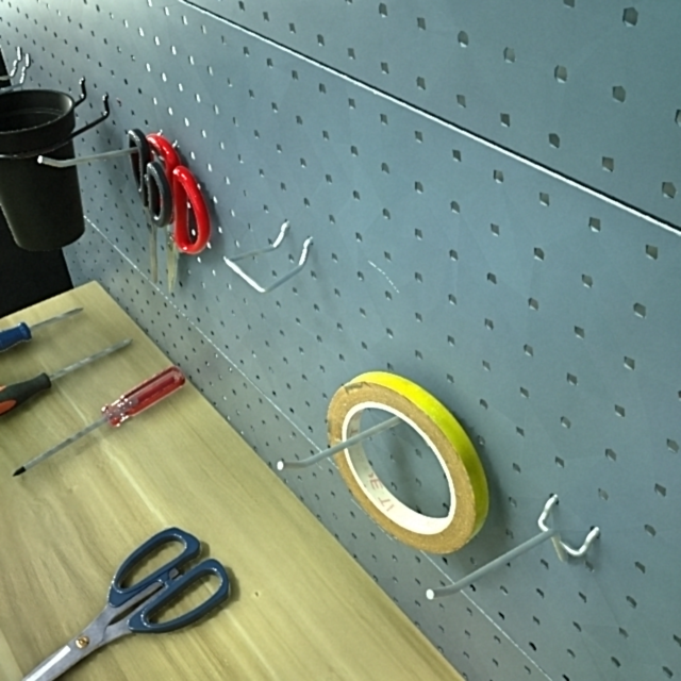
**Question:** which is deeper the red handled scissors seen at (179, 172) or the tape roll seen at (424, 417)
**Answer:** The red handled scissors.

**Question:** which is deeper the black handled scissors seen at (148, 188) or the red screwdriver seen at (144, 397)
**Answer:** The red screwdriver.

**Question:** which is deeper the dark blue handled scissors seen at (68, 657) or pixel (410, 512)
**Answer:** The dark blue handled scissors seen at (68, 657).

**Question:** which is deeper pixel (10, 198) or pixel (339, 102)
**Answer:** Pixel (10, 198).

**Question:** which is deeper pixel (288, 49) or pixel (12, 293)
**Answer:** Pixel (12, 293).

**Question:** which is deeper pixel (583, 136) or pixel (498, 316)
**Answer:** Pixel (498, 316).

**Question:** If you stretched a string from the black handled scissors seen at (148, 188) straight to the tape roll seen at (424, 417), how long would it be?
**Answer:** Roughly 30 cm.

